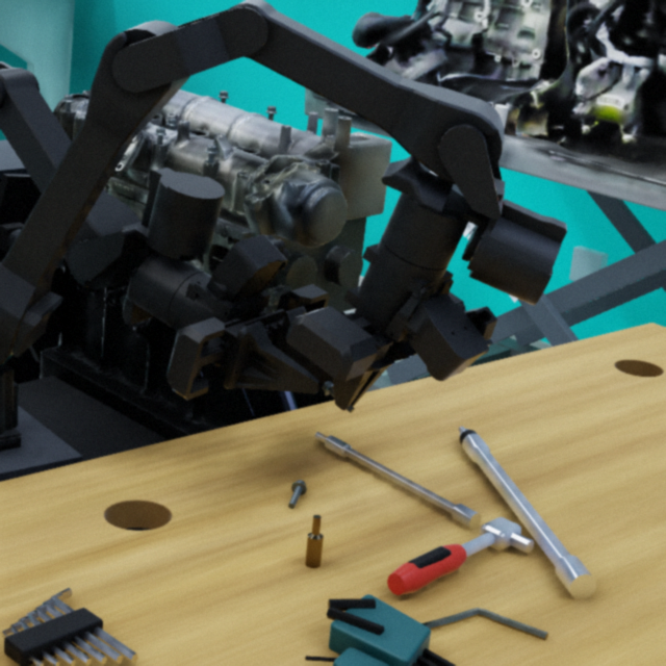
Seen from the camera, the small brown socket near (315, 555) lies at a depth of 106.2 cm.
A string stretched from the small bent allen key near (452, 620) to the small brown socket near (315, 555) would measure 11.9 cm.
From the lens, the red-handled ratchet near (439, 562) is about 105.2 cm away.
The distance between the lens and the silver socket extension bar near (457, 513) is 115.4 cm.
